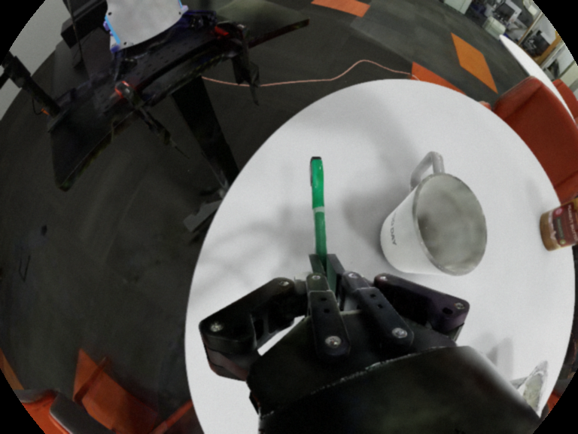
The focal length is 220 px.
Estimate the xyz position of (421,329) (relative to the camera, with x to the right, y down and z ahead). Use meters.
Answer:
(0.055, 0.047, 0.075)

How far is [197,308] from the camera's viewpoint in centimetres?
21.5

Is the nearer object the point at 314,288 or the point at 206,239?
the point at 314,288

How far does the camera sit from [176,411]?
640 millimetres

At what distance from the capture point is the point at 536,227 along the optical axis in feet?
0.843

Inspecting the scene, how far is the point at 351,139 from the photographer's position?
0.916ft

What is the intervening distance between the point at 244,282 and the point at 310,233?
0.088 m

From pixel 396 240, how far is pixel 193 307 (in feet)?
0.718

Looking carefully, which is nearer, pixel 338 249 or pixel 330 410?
pixel 330 410

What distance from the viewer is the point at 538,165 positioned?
30.7 centimetres

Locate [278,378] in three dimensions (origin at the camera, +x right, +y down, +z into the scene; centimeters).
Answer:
(-0.3, 5.0, 5.8)

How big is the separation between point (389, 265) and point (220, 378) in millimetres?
228

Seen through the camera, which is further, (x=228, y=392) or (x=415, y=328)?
(x=228, y=392)

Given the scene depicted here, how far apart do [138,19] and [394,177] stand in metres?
0.504

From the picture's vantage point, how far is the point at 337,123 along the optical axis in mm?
286

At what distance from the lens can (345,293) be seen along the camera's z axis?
0.123m

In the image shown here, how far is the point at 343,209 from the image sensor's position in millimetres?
251
